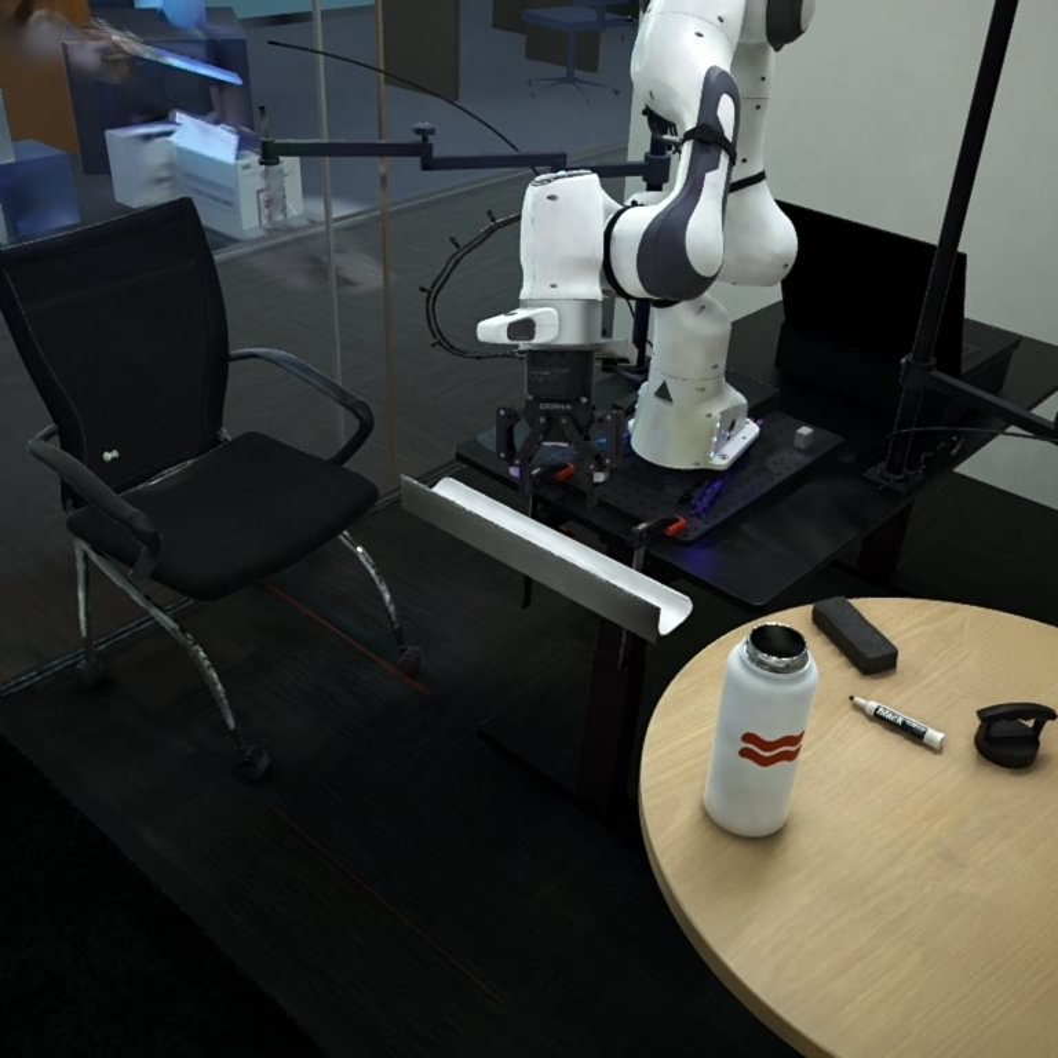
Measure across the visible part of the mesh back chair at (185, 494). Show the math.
Physical span: about 55.8 cm
Endpoints: (64, 520), (349, 459)
Span in pixels = sqrt((349 - 64)^2 + (520 - 459)^2) = 291 px
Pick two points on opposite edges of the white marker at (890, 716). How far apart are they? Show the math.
Physical span: about 11.7 cm
Endpoints: (850, 696), (942, 742)
Span in pixels = sqrt((942 - 850)^2 + (742 - 696)^2) = 103 px
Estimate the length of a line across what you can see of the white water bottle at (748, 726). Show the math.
Physical span: about 8.8 cm
Endpoints: (716, 720), (804, 738)
Span in pixels = sqrt((804 - 716)^2 + (738 - 720)^2) = 90 px
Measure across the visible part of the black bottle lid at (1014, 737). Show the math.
Physical span: about 7.6 cm
Endpoints: (1013, 768), (1017, 702)
Span in pixels = sqrt((1017 - 1013)^2 + (768 - 702)^2) = 66 px
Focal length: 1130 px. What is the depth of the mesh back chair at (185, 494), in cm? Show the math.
Depth = focal length * physical span / span in pixels = 1130 * 55.8 / 291 = 216.7 cm
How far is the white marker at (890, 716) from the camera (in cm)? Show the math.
Depth = focal length * physical span / span in pixels = 1130 * 11.7 / 103 = 128.4 cm
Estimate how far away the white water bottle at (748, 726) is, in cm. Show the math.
Depth = focal length * physical span / span in pixels = 1130 * 8.8 / 90 = 110.5 cm
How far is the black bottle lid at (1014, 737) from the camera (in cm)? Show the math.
Depth = focal length * physical span / span in pixels = 1130 * 7.6 / 66 = 130.1 cm
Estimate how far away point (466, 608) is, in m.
2.64
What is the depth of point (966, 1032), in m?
1.01
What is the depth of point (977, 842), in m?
1.19
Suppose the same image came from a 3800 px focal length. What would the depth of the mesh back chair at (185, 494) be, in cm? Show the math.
Depth = focal length * physical span / span in pixels = 3800 * 55.8 / 291 = 728.7 cm
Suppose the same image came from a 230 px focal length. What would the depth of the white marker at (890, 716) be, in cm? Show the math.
Depth = focal length * physical span / span in pixels = 230 * 11.7 / 103 = 26.1 cm
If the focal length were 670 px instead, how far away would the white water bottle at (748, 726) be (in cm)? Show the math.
Depth = focal length * physical span / span in pixels = 670 * 8.8 / 90 = 65.5 cm
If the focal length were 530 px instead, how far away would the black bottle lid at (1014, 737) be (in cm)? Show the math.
Depth = focal length * physical span / span in pixels = 530 * 7.6 / 66 = 61.0 cm
